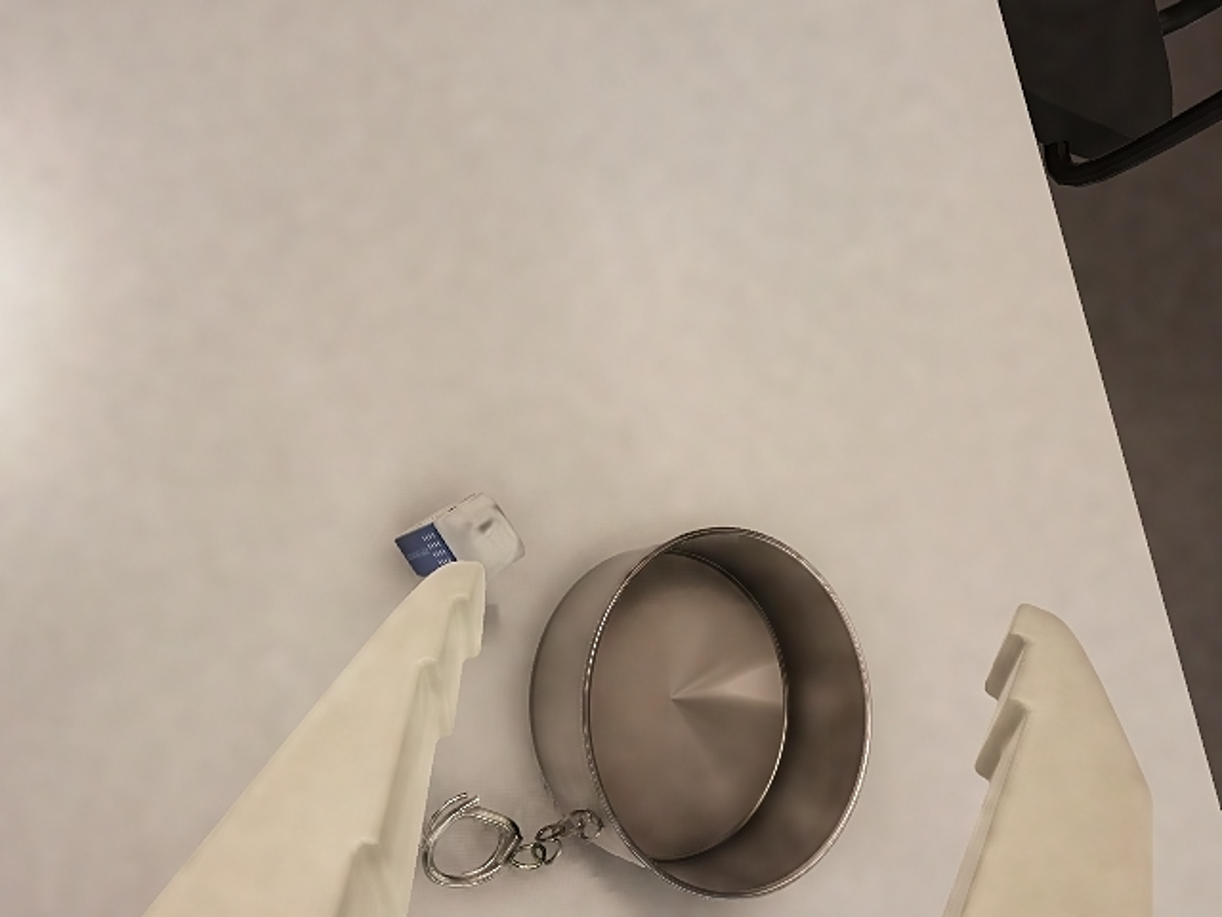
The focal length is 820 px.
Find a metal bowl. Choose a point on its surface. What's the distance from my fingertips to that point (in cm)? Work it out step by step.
Where the fingertips would meet: at (613, 564), depth ≈ 10.5 cm
Metal bowl: at (707, 738), depth ≈ 21.1 cm
Ahead = object depth − fingertip depth = 21.1 − 10.5 = 10.6 cm
Right of the fingertips ≈ 2.4 cm
Down from the fingertips ≈ 5.8 cm
Total distance = √(ahead² + right² + down²) = √(10.6² + 2.4² + 5.8²) = 12.3 cm
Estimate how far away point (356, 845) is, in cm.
6.8
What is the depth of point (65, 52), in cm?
17.5
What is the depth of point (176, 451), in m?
0.169
